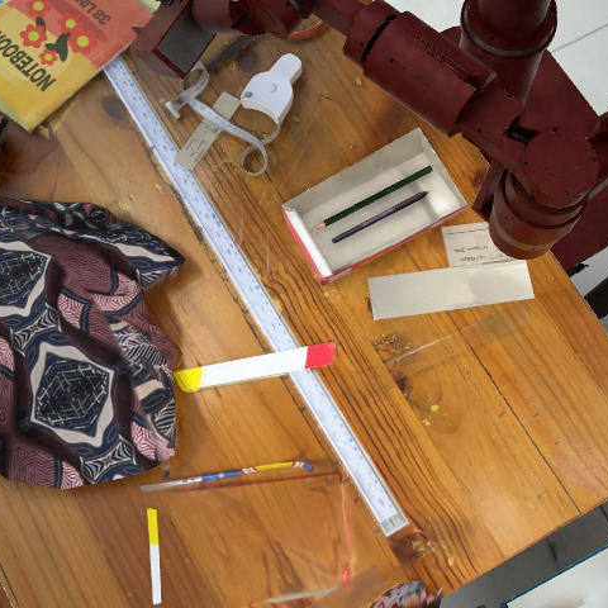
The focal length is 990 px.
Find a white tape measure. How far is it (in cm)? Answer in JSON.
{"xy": [267, 90], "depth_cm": 117.3}
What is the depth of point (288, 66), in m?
1.183
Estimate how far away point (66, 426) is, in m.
1.020
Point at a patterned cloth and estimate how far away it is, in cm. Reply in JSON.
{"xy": [53, 329], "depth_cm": 101.3}
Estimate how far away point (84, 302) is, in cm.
103.0
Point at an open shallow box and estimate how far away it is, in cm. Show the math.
Location: (314, 248)
Endpoints: (300, 249), (444, 167)
Size in pixels = sqrt((444 - 300)**2 + (249 - 167)**2) = 166 px
Real size ~ 19.7 cm
Distance = focal length * real size / size in pixels = 990 * 19.7 / 166 = 117.5 cm
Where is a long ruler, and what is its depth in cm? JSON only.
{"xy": [191, 199], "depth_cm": 114.3}
